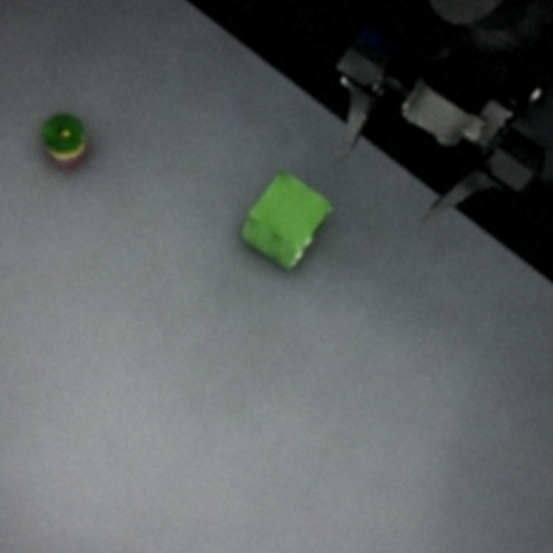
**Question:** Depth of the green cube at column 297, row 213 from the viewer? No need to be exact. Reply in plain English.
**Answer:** That's 0.80 m.

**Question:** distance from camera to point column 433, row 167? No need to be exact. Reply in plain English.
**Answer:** Somewhere near 1.50 m.

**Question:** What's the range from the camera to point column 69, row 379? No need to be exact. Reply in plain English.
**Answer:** 0.77 m, roughly.

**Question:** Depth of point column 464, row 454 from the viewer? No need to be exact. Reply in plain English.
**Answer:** Somewhere near 0.81 m.

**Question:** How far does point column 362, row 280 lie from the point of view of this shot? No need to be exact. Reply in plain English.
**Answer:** Maybe 0.85 m.

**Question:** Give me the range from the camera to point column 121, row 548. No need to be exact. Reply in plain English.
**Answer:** Close to 0.73 m.

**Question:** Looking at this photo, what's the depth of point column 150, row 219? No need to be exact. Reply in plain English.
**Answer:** It's roughly 0.84 m from the lens.

